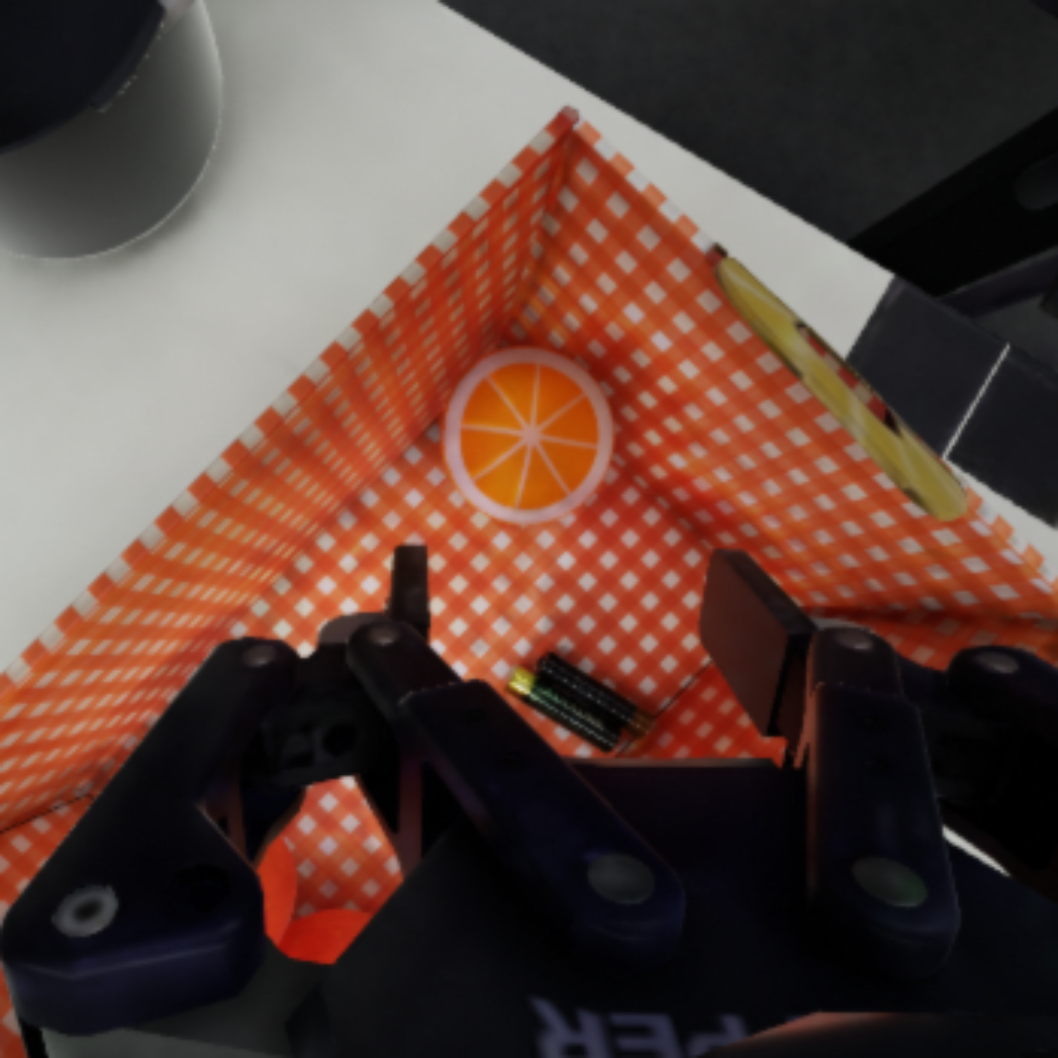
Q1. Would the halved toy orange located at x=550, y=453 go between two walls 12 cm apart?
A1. yes

